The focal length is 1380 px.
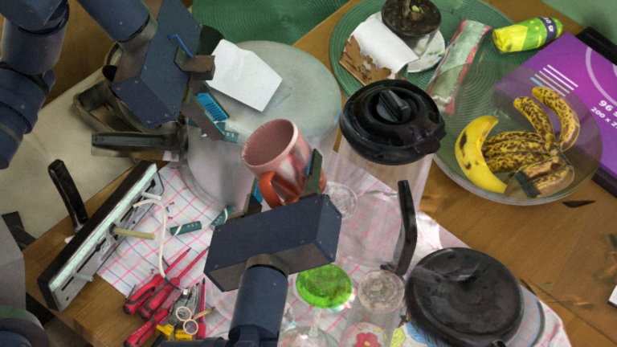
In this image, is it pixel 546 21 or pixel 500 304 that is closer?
pixel 500 304

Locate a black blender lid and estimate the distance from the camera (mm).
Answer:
(407,115), 1881 mm

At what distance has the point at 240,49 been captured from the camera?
202.5cm

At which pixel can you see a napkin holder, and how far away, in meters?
[366,55], 2.279 meters

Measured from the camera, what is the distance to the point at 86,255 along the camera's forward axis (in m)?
1.940

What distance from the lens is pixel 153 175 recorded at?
2.050 metres

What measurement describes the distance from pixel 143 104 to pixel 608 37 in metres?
1.145

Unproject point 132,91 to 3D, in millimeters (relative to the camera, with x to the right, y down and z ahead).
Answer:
(-201, -94, 1572)

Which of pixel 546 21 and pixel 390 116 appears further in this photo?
pixel 546 21

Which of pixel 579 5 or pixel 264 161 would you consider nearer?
pixel 264 161

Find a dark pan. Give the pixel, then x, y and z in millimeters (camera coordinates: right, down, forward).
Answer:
(480,300), at (250, 185, 2001)

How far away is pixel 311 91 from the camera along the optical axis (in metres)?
2.039

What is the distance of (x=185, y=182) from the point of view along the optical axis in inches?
83.05

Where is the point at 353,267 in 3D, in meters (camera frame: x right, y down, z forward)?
(0.066, 0.139, 2.048)

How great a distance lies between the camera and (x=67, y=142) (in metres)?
2.513

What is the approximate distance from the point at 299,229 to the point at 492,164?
627mm

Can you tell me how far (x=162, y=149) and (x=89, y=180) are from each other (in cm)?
41.8

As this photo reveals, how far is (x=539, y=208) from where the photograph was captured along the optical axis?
7.142 ft

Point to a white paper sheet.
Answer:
(245, 71)

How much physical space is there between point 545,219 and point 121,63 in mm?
841

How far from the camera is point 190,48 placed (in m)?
1.665
